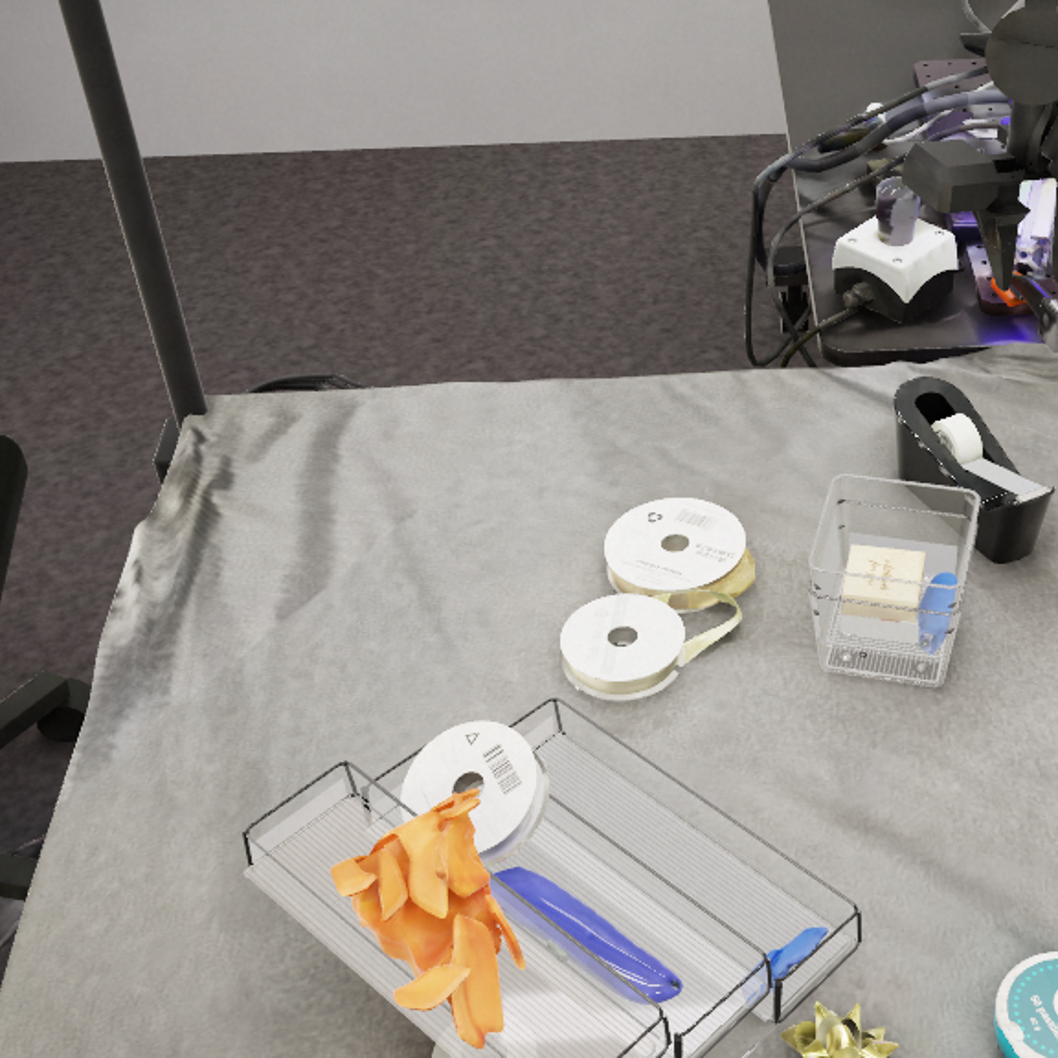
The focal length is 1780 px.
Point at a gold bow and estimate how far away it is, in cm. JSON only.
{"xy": [816, 1036], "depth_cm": 94.9}
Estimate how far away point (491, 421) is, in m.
1.40
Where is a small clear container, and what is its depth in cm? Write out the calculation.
Pixel: (948, 509)
Endpoints: (815, 531), (969, 552)
Size in the image = √((969 − 815)² + (552 − 531)²) = 155 px
True size ≈ 10.6 cm
Distance from the camera = focal length × true size ÷ size in the image = 1780 × 10.6 ÷ 155 = 121.7 cm
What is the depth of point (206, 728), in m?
1.15
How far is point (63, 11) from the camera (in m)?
1.16
